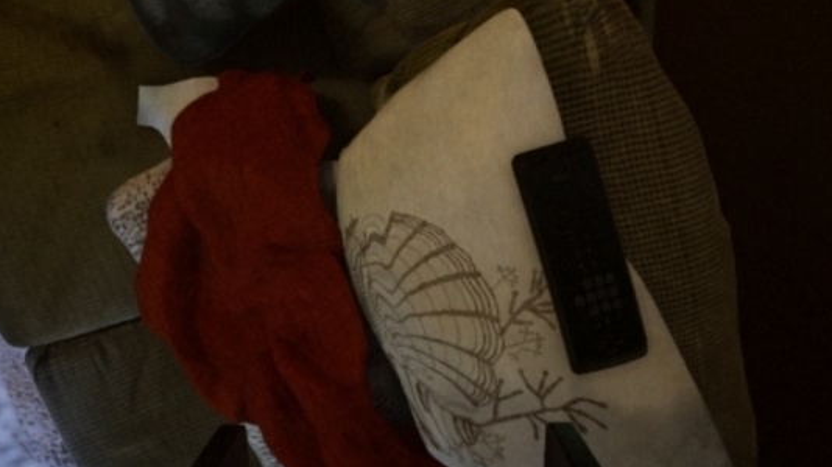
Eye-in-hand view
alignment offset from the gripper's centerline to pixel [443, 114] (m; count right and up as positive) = (+0.03, +0.12)
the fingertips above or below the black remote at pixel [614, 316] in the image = below
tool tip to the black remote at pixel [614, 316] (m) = 0.21
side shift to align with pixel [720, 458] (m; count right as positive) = +0.21
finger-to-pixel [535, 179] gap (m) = 0.19
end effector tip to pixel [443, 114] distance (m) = 0.23
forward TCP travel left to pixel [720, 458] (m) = 0.13
